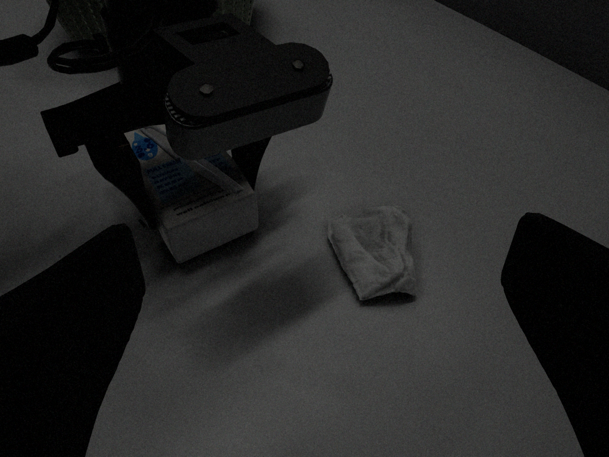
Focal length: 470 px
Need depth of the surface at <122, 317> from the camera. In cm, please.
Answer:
11.0 cm.
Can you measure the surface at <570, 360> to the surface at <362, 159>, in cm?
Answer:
31.8 cm.
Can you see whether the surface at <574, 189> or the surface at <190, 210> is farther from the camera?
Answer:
The surface at <574, 189>.
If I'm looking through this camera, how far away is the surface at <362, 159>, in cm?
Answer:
40.0 cm.
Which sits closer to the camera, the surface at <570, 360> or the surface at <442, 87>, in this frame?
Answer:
The surface at <570, 360>.
